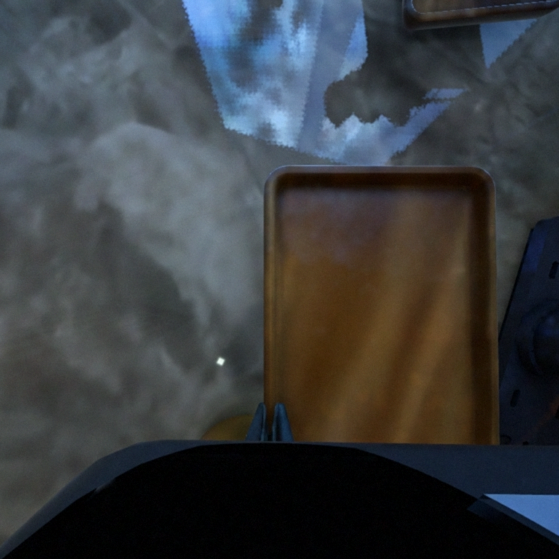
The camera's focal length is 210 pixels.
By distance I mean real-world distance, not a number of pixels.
Quick check: how far is the spot at (378,551) from the spot at (383,453)?
=> Best guess: 0.6 cm.
Verify: the spot at (535,304) has smaller depth from the camera than the spot at (383,453).
=> no
For this image, determine the depth of the spot at (343,183).
=> It's roughly 11.1 cm from the lens.
Quick one: the spot at (300,199) or the spot at (378,551), which is farther out from the camera?
=> The spot at (300,199) is further away.
How far is the spot at (464,261) from me, looking through this camera?
=> Roughly 11.2 cm.
Camera distance of the spot at (451,223)?
=> Roughly 11.2 cm from the viewpoint.
